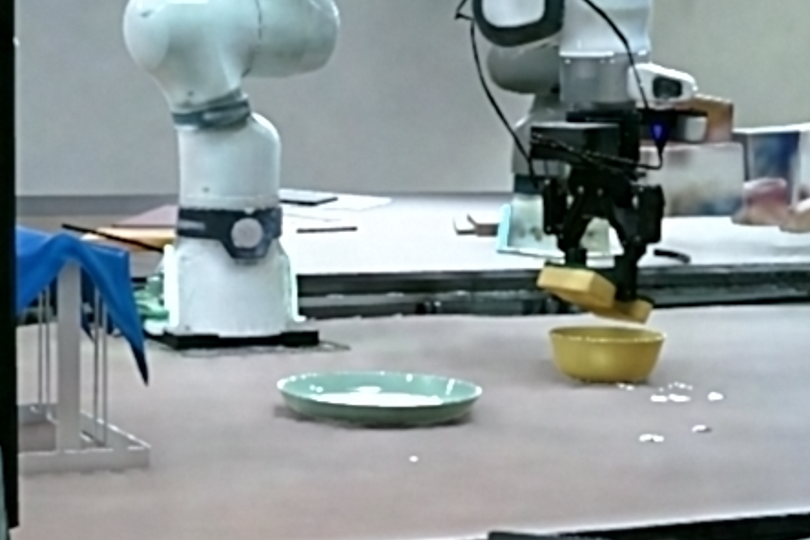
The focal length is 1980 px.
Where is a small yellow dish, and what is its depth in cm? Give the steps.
Pixel: (604, 349)
Edge pixels: (552, 354), (658, 354)
Size in pixels = 658 - 552 = 106 px
True size: about 10.5 cm
Depth = focal length * true size / size in pixels = 1980 * 10.5 / 106 = 196.1 cm
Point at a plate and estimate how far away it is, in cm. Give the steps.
Pixel: (422, 396)
Edge pixels: (285, 398), (477, 398)
Size in pixels = 477 - 285 = 192 px
True size: about 17.2 cm
Depth = focal length * true size / size in pixels = 1980 * 17.2 / 192 = 177.4 cm
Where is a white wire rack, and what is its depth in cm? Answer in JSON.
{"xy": [119, 455], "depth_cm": 153.1}
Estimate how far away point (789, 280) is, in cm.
348.9
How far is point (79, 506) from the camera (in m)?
1.403
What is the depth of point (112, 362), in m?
2.108
